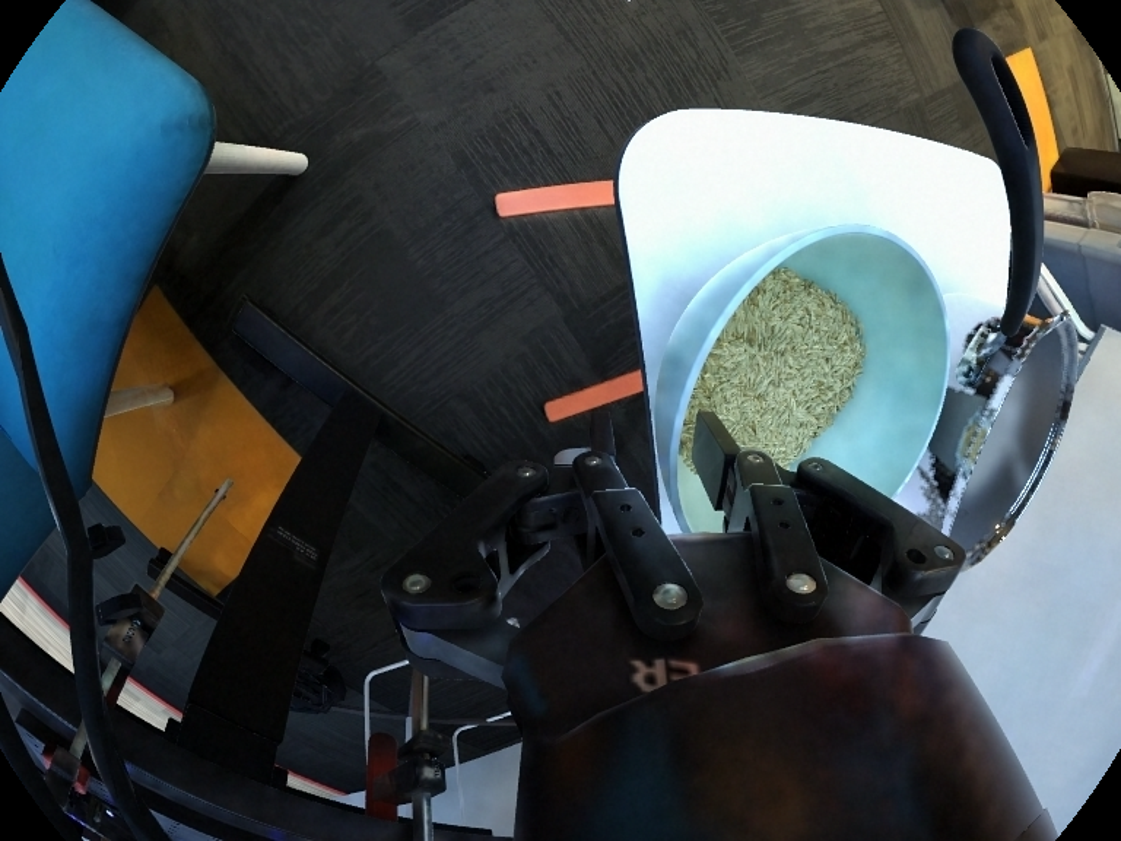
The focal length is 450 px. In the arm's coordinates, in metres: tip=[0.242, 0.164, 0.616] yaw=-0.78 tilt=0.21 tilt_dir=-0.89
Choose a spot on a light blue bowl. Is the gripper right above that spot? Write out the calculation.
Light blue bowl: pixel (908, 298)
Going straight down, the gripper lands at: (512, 267)
Gap right in the image ≈ 0.118 m
Gap up in the image ≈ 0.060 m (measured parallel to the ground, though from here the point appears below the landing spot)
Image right, in the arm's axes = (cos(yaw), sin(yaw)) = (cos(-0.78), sin(-0.78)) = (0.711, -0.703)
Image up, in the arm's axes = (-sin(yaw), cos(yaw)) = (0.703, 0.711)
Move = gap right · image right + gap up · image up = 0.118 · (0.711, -0.703) + 0.060 · (0.703, 0.711) = (0.126, -0.040) m
New position = tip + move = (0.242, 0.164) + (0.126, -0.040) = (0.368, 0.124) m
Distance to move = √(0.126² + (-0.040)²) = 0.132 m
Lined up (within 0.02 m)? 0.132 ≥ 0.02, so no
